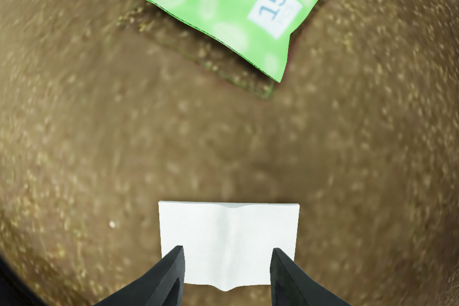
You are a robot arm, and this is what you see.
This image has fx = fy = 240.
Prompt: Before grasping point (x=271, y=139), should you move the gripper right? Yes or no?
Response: yes

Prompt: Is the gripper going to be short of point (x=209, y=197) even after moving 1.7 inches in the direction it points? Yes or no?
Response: no

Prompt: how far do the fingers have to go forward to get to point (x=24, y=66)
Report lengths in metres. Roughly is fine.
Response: 0.06 metres

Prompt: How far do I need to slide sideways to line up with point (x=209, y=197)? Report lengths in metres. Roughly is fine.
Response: left by 0.01 metres

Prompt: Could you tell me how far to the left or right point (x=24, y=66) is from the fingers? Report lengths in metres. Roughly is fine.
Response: left by 0.15 metres

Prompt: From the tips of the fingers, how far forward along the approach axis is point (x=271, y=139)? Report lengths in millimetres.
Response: 39 millimetres

